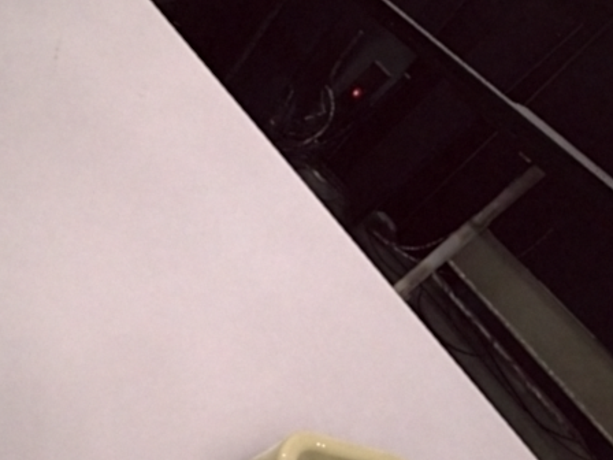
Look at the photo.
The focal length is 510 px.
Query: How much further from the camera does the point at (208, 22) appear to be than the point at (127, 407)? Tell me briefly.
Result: Around 1.55 m, I think.
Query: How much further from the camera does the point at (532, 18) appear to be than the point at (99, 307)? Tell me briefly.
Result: Around 1.43 m, I think.
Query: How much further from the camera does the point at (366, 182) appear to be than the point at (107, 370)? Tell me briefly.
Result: Around 1.79 m, I think.
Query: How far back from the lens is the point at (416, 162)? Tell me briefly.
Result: Around 1.77 m.
